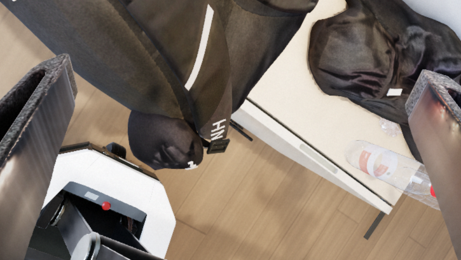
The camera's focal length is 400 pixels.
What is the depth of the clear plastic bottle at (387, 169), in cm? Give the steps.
True span ≈ 5.8 cm
Endpoints: (383, 181), (395, 152)
Span in the image = sqrt((395 - 383)^2 + (181 - 152)^2) = 31 px
Depth = focal length * true span / span in the image = 400 * 5.8 / 31 = 74.8 cm
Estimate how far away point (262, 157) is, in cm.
153.8
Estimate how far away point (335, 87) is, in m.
0.747
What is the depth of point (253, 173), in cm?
153.8
